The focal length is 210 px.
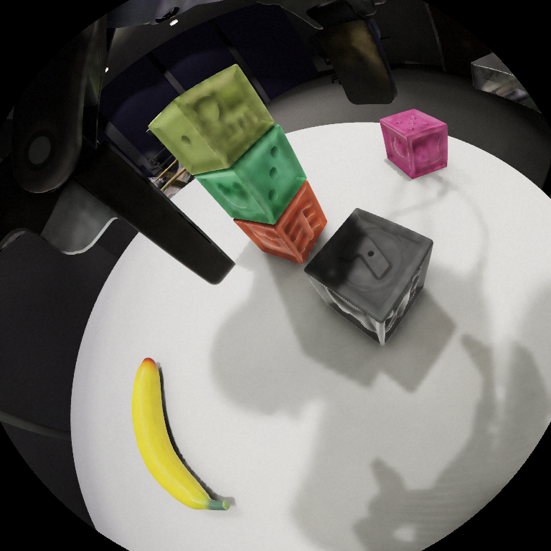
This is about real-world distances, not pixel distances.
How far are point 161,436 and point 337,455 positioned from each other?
0.159 metres

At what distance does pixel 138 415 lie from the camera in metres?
0.149

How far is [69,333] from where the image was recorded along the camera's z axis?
2.072 ft

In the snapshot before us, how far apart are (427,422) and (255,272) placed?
195 millimetres

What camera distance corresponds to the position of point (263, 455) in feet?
0.394

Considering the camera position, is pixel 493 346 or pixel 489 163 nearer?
pixel 493 346

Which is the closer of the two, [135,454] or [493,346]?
[493,346]

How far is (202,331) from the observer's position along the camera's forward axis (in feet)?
0.689

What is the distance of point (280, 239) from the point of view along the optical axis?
176mm

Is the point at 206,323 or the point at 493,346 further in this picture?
the point at 206,323

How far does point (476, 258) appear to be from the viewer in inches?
4.46

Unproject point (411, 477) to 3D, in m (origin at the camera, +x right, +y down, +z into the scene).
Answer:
(0.083, 0.123, 0.070)

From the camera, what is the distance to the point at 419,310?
124mm

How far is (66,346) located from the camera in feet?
1.891

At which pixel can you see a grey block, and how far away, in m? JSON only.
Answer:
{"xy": [378, 291], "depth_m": 0.096}

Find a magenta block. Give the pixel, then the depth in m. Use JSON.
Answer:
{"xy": [405, 148], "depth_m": 0.158}

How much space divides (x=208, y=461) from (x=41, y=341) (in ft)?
3.100

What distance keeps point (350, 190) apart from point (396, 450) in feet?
0.769

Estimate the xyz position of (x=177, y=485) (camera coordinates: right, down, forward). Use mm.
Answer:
(-80, 172, 102)

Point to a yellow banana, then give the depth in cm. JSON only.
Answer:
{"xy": [153, 427], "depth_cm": 14.5}

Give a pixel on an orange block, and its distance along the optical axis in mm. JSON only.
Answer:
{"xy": [296, 245], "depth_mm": 181}

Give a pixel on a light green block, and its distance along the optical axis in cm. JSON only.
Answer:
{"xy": [187, 129], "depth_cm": 9.8}
